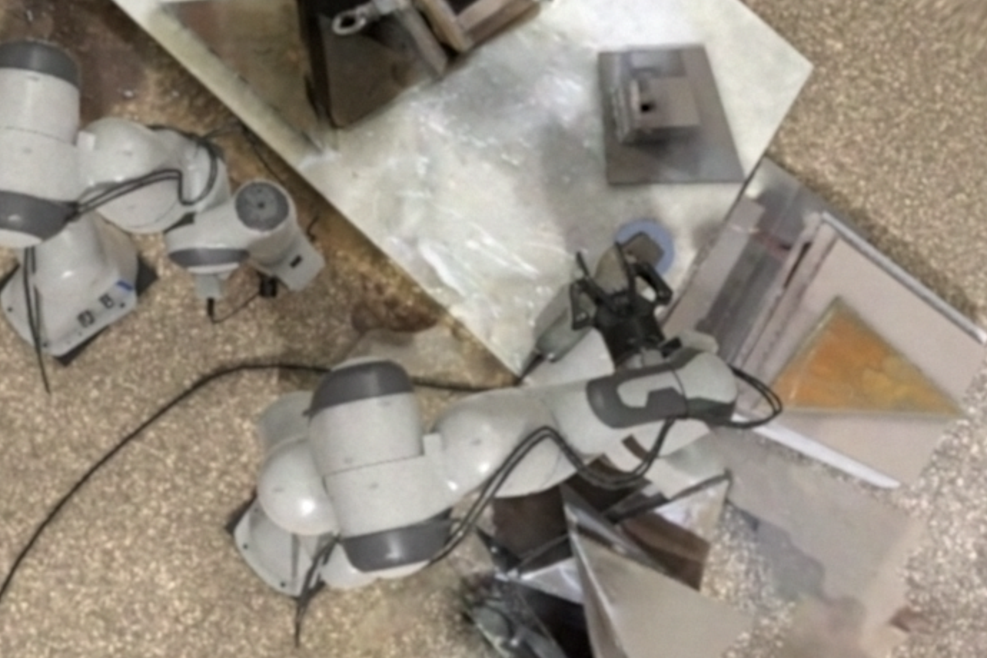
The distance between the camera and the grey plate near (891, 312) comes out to 1.8 m.
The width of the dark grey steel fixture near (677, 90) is 0.2 m.
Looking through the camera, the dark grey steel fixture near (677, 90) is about 1.9 m away.
